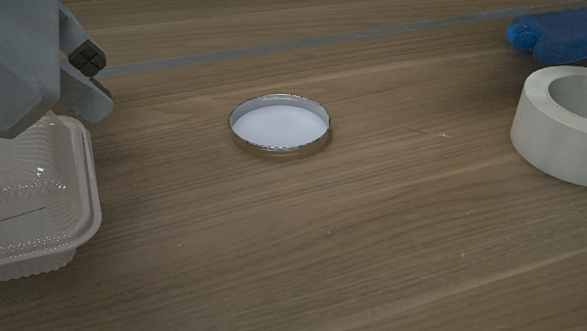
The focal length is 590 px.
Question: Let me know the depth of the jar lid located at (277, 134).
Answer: About 0.504 m.

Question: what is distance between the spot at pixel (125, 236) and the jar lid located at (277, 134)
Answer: About 0.159 m.

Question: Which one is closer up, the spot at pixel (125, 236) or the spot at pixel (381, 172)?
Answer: The spot at pixel (125, 236).

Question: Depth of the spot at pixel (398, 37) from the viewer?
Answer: About 0.672 m.

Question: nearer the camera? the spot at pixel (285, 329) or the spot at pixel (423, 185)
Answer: The spot at pixel (285, 329).

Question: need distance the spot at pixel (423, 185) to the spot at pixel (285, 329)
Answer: About 0.173 m.

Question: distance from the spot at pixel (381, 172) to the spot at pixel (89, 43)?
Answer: About 0.233 m.

